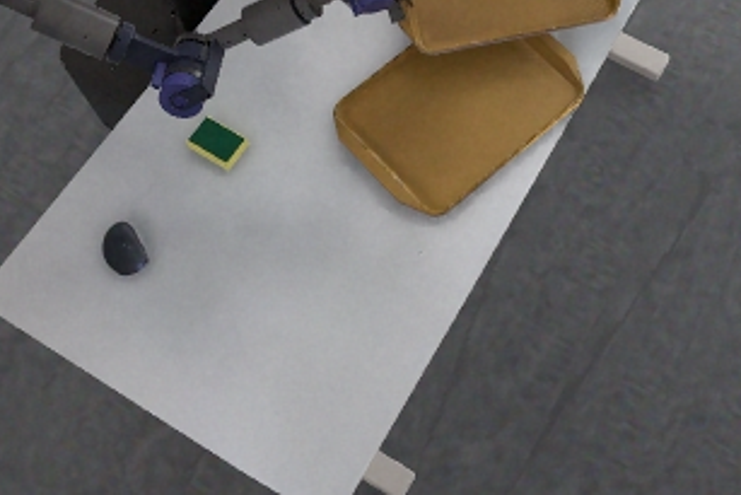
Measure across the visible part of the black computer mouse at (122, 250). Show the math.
Real size ≈ 9.7 cm
Endpoints: (109, 227), (135, 272)
Size in pixels = √((135 − 109)² + (272 − 227)²) = 52 px
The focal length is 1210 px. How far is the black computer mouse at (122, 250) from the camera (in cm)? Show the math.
Depth = focal length × real size ÷ size in pixels = 1210 × 9.7 ÷ 52 = 225.7 cm
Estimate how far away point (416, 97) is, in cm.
229.1
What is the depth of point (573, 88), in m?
2.279
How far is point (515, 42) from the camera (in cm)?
233.2
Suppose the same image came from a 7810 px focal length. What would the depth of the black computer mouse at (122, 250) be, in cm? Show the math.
Depth = focal length × real size ÷ size in pixels = 7810 × 9.7 ÷ 52 = 1456.9 cm
